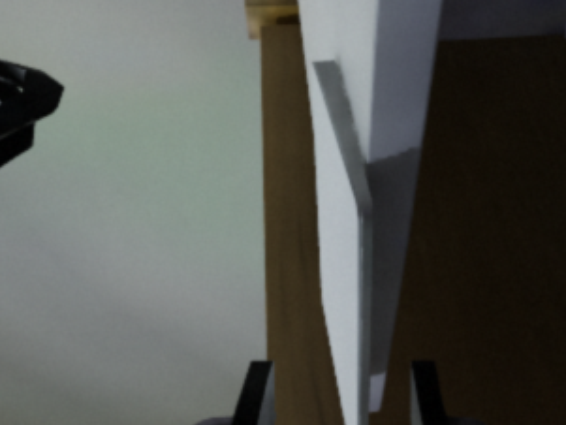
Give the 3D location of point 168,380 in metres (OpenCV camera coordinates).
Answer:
(-0.374, 0.558, 2.017)

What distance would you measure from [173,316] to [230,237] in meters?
0.398

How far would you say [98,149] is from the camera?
1198 mm

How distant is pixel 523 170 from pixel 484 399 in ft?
0.892

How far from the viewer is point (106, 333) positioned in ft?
5.760

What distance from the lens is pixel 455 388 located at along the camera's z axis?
1.510ft

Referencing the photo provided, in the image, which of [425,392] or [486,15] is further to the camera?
[486,15]

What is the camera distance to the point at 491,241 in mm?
549

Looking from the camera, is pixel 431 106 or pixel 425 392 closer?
pixel 425 392

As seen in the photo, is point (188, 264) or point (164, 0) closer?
point (164, 0)

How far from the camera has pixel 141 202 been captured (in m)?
1.325

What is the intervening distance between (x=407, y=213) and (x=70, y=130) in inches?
42.10

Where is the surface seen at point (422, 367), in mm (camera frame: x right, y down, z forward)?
(43, 47, 175)

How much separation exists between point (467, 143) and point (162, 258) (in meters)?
1.011

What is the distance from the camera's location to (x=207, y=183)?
1287 mm

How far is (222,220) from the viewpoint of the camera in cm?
138.9

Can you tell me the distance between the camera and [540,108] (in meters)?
0.672
